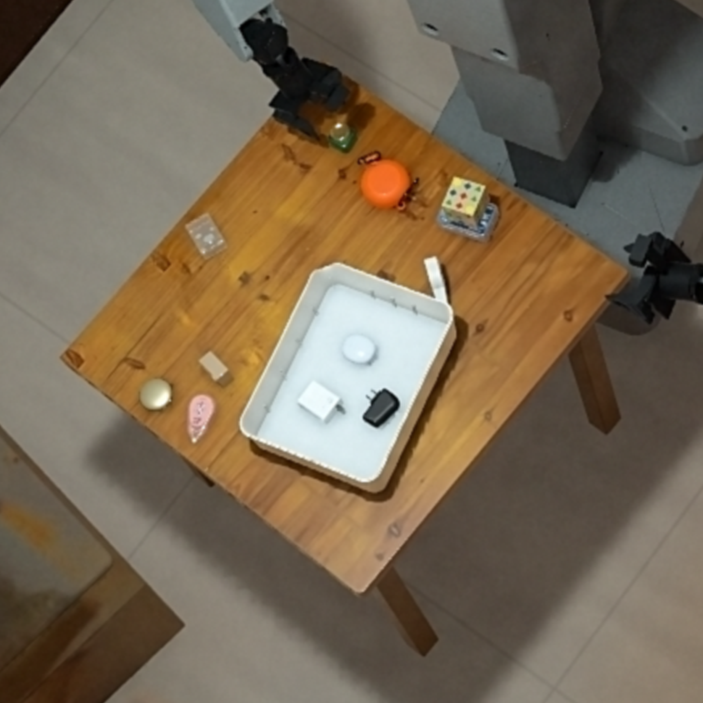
**Question:** Quick one: depth of the clear plastic box at <203, 237>? I need it in meters. Tell me briefly.
**Answer:** Looks like 4.25 m.

**Question:** the depth at the orange round case at <381, 176>? I need it in meters. Tell me briefly.
**Answer:** The camera is 4.21 m from the orange round case at <381, 176>.

**Question:** Let me know the depth of the pink correction tape at <202, 418>. I need it in meters. Tell me briefly.
**Answer:** About 4.14 m.

**Question:** Could you check which is nearer to the camera, the white storage tray at <415, 320> or the point at <4, 55>? Tell me briefly.
**Answer:** The white storage tray at <415, 320> is the nearer one.

**Question:** How much is the distance from the orange round case at <381, 176> to the pink correction tape at <202, 418>? I need it in meters. Tell me briefly.
**Answer:** Estimated: 0.49 m.

